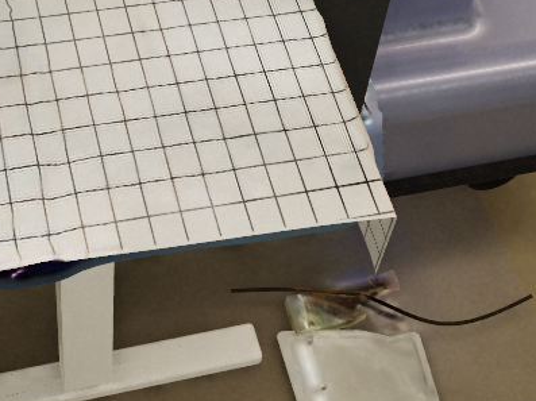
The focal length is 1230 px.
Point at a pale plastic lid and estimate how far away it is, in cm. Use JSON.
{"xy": [367, 396], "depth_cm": 209.7}
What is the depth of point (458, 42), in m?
2.146
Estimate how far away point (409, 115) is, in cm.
205.7
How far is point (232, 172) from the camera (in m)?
1.487
